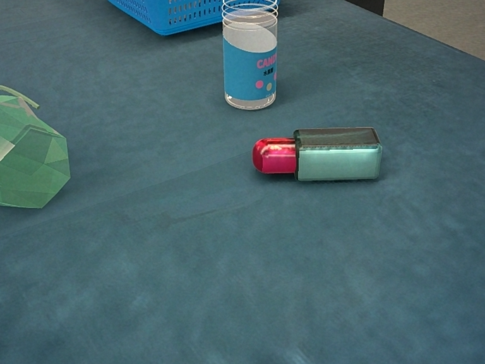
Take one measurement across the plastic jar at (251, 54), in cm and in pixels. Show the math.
Actual size: about 5.3 cm
Opposite edges: (223, 54), (276, 54)
Apparent size = 276 - 223 = 53 px
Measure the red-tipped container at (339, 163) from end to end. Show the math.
Actual size: about 7.3 cm
Opposite edges: (295, 155), (382, 152)
Apparent size = sqrt((382 - 295)^2 + (155 - 152)^2) = 87 px
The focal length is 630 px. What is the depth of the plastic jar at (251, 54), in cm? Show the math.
Distance = focal length * actual size / apparent size = 630 * 5.3 / 53 = 63.0 cm
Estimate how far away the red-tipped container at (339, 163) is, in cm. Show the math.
Distance = focal length * actual size / apparent size = 630 * 7.3 / 87 = 52.9 cm
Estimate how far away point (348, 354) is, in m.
0.391
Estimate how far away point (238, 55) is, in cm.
61.5
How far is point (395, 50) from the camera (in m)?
0.772
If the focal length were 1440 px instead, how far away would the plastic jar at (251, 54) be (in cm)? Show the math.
Distance = focal length * actual size / apparent size = 1440 * 5.3 / 53 = 144.0 cm
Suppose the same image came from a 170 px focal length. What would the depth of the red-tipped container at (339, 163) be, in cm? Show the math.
Distance = focal length * actual size / apparent size = 170 * 7.3 / 87 = 14.3 cm
